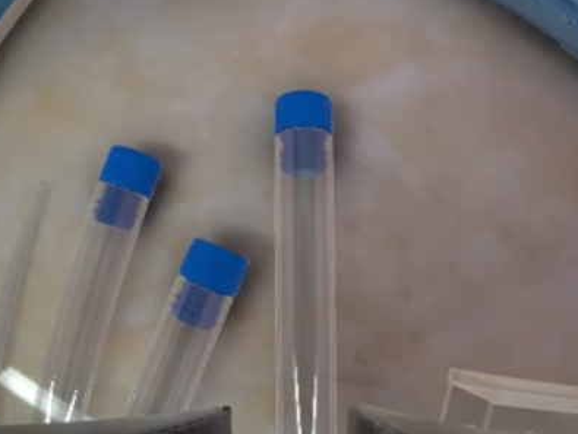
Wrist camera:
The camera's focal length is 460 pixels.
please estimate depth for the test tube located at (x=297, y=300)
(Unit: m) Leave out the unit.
0.105
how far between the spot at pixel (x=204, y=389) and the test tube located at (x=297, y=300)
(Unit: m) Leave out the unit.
0.039
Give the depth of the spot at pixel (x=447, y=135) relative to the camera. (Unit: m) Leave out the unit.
0.128
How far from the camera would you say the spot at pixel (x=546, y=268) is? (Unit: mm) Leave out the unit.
118
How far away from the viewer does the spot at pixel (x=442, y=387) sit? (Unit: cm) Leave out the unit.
11.3
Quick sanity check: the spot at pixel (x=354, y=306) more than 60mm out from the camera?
yes
